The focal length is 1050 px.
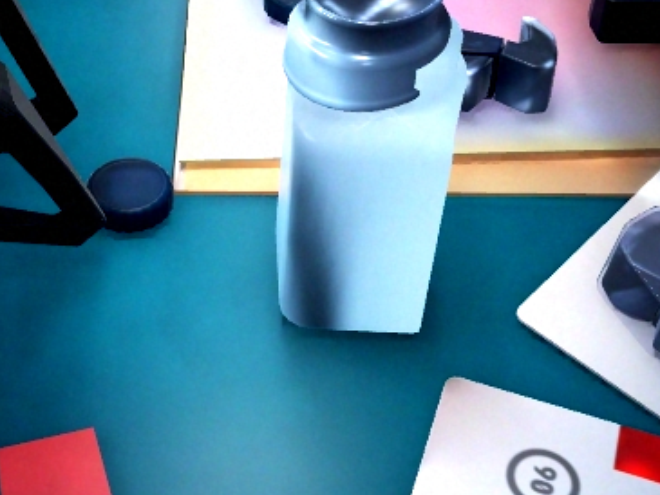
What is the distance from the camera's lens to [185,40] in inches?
18.12

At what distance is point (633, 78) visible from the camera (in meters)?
0.454

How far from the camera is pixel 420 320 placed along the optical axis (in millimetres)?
347

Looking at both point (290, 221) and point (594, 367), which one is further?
point (594, 367)

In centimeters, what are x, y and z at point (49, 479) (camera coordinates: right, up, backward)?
(-8.2, -6.8, -30.4)

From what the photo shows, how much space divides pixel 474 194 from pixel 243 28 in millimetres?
136

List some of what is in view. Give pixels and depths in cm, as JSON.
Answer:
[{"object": "dark blue knob", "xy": [131, 196], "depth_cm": 37.7}, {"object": "pale blue bottle", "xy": [369, 230], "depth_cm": 31.6}]

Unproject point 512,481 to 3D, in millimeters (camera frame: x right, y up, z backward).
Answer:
(54, -69, -313)

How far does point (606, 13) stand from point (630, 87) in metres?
0.036

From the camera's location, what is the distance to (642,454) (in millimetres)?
322

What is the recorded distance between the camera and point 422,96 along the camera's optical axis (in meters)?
0.296

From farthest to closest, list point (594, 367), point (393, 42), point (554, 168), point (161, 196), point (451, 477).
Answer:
point (554, 168) > point (161, 196) > point (594, 367) > point (451, 477) > point (393, 42)

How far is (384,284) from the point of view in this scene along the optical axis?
333 mm

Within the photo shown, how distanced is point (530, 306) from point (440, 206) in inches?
2.81

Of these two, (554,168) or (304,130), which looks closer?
(304,130)

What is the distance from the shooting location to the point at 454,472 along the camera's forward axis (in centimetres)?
31.3

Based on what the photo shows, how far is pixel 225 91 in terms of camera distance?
0.431 m
